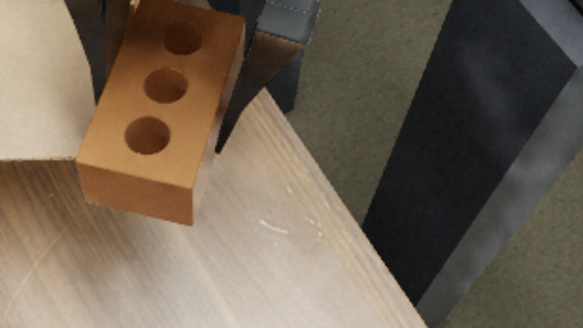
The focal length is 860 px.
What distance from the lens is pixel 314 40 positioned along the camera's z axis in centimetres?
178.0

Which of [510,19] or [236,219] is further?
[510,19]

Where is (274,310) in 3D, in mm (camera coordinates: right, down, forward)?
(-11, 97, 569)

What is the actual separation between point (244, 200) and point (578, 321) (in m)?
1.116

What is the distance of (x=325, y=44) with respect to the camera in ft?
5.834

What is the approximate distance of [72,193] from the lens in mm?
595

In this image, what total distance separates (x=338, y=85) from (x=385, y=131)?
0.446 feet

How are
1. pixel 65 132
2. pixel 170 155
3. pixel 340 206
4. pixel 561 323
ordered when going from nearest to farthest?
pixel 170 155
pixel 65 132
pixel 340 206
pixel 561 323

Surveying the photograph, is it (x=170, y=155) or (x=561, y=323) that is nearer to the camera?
(x=170, y=155)

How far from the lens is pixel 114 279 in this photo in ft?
1.865

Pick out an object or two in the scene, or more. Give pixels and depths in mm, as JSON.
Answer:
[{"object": "orange-brown block", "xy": [148, 161], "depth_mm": 380}]

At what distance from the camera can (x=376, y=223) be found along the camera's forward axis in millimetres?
1204

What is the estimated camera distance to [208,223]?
0.594 meters

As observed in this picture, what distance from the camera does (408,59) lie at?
5.839ft

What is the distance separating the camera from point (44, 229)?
1.906 feet

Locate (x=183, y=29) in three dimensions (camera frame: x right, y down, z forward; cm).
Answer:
(-5.3, -6.6, 42.5)

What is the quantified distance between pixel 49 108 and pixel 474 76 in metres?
0.469

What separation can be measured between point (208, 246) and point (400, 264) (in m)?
0.648
